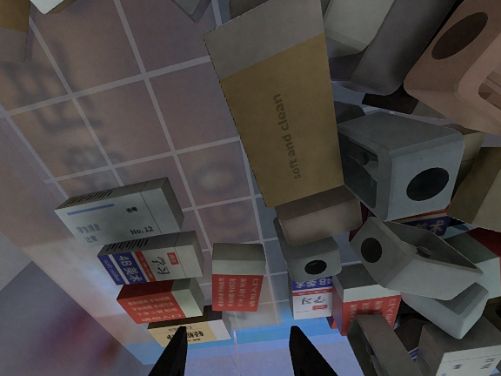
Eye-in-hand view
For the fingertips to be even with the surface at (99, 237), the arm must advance 9 mm.
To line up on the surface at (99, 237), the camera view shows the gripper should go up.
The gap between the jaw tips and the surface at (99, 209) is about 88 mm.
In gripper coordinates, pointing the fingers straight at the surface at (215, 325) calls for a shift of 13 mm to the left and 25 mm down.
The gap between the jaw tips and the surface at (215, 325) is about 37 mm.
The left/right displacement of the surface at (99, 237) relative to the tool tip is 64 mm to the left.
